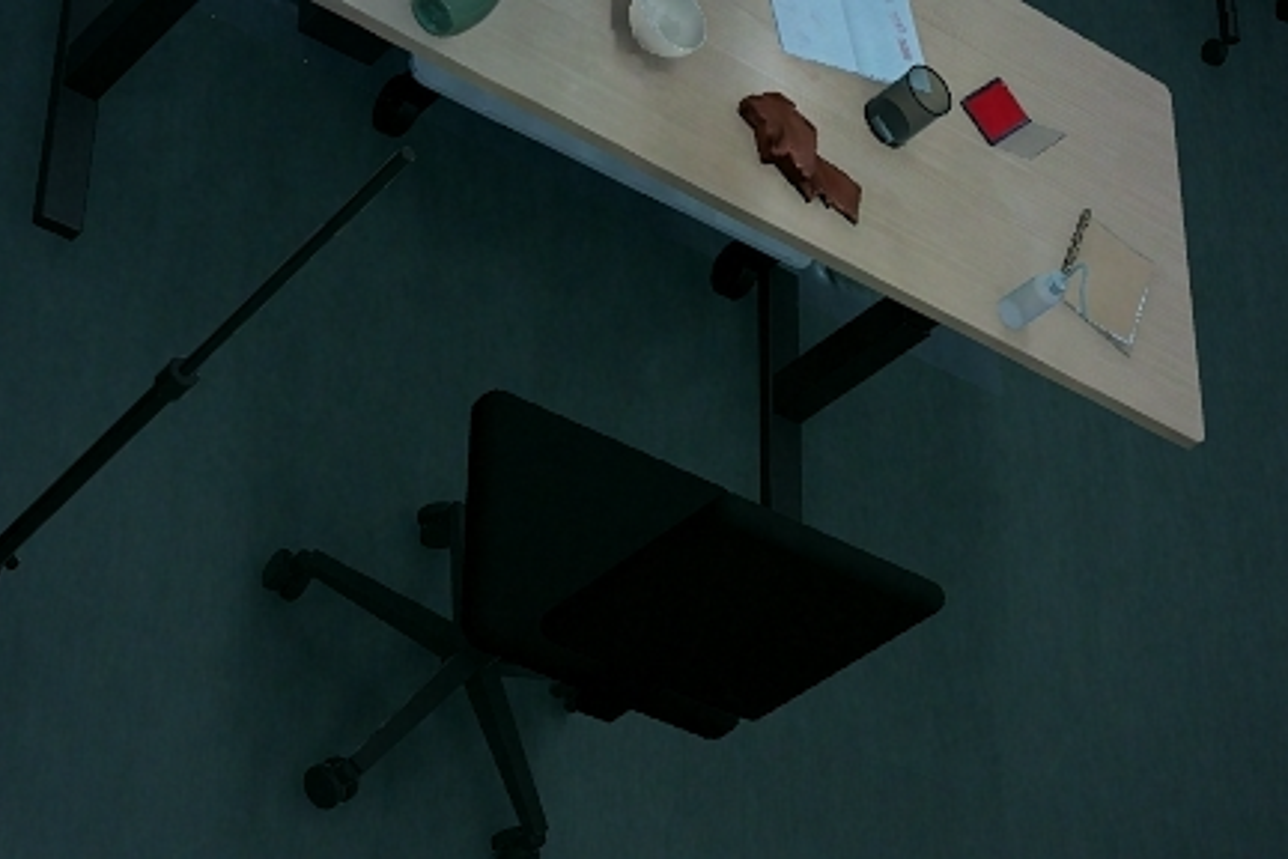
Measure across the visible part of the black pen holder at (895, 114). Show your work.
Real size ≈ 13.2 cm
Opposite edges: (871, 134), (942, 80)
Size in the image = √((942 − 871)² + (134 − 80)²) = 89 px
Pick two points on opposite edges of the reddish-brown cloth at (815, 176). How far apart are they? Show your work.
Real size ≈ 24.1 cm
Opposite edges: (745, 97), (856, 223)
Size in the image = √((856 − 745)² + (223 − 97)²) = 168 px
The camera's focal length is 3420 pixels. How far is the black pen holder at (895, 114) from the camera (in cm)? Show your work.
Depth = focal length × real size ÷ size in the image = 3420 × 13.2 ÷ 89 = 507.2 cm
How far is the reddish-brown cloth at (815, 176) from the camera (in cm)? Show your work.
Depth = focal length × real size ÷ size in the image = 3420 × 24.1 ÷ 168 = 490.6 cm
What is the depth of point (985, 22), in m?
5.343
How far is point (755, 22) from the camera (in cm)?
496.8
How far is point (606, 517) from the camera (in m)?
4.694
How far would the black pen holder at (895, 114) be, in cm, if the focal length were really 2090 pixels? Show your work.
Depth = focal length × real size ÷ size in the image = 2090 × 13.2 ÷ 89 = 310.0 cm
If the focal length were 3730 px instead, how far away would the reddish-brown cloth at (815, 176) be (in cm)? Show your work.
Depth = focal length × real size ÷ size in the image = 3730 × 24.1 ÷ 168 = 535.1 cm
